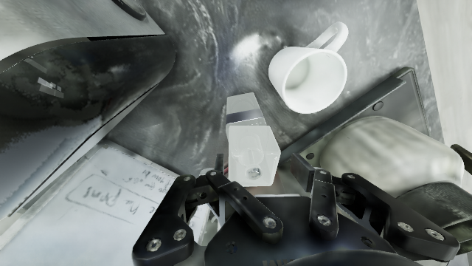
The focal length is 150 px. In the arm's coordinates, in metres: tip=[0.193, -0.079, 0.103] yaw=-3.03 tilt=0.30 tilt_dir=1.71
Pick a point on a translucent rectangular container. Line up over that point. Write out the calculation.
Translucent rectangular container: at (250, 111)
Where the gripper would land: (246, 115)
Gap right in the picture ~ -0.003 m
Gap up in the picture ~ 0.035 m
Picture right, in the arm's axes = (cos(yaw), sin(yaw)) = (cos(-3.03), sin(-3.03)) = (-0.994, -0.111)
Picture up, in the arm's axes = (-sin(yaw), cos(yaw)) = (0.111, -0.994)
Move = gap right * picture right + gap up * picture up = -0.003 * (-0.994, -0.111) + 0.035 * (0.111, -0.994) = (0.007, -0.034) m
Target = tip + move = (0.193, -0.079) + (0.007, -0.034) = (0.200, -0.113) m
Length of the move = sqrt(0.007**2 + (-0.034)**2) = 0.035 m
Lined up to begin with (within 0.02 m)? 0.035 >= 0.02, so no
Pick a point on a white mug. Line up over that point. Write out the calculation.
White mug: at (312, 66)
Where the gripper would land: (246, 115)
Gap right in the picture ~ 0.092 m
Gap up in the picture ~ 0.081 m
Picture right, in the arm's axes = (cos(yaw), sin(yaw)) = (cos(-3.03), sin(-3.03)) = (-0.994, -0.111)
Picture up, in the arm's axes = (-sin(yaw), cos(yaw)) = (0.111, -0.994)
Move = gap right * picture right + gap up * picture up = 0.092 * (-0.994, -0.111) + 0.081 * (0.111, -0.994) = (-0.082, -0.091) m
Target = tip + move = (0.193, -0.079) + (-0.082, -0.091) = (0.111, -0.170) m
Length of the move = sqrt((-0.082)**2 + (-0.091)**2) = 0.122 m
Lined up to begin with (within 0.02 m)? 0.122 >= 0.02, so no
